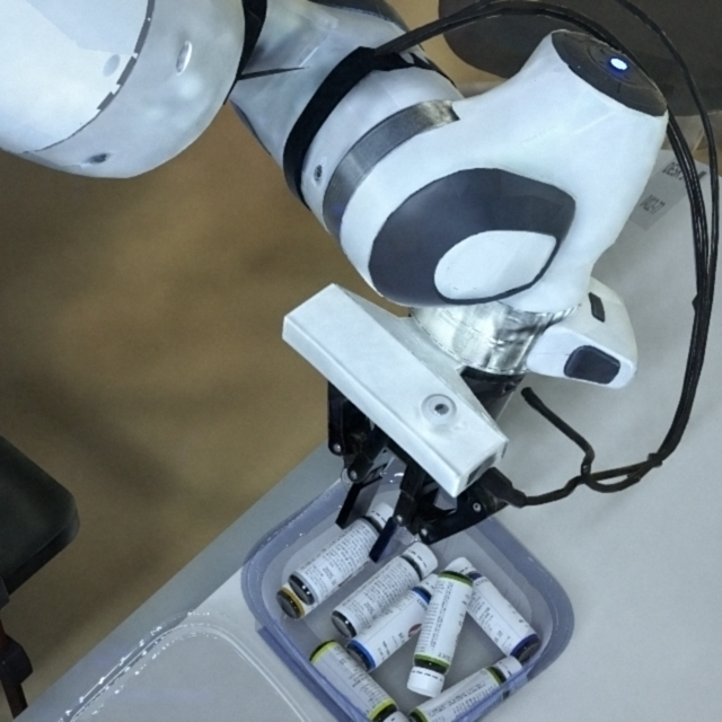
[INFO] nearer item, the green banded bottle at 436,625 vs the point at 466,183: The point at 466,183
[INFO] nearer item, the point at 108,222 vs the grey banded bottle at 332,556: The grey banded bottle at 332,556
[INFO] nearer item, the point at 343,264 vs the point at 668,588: The point at 668,588
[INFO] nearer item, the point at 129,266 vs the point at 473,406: The point at 473,406
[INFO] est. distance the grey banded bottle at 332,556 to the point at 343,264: 121 cm
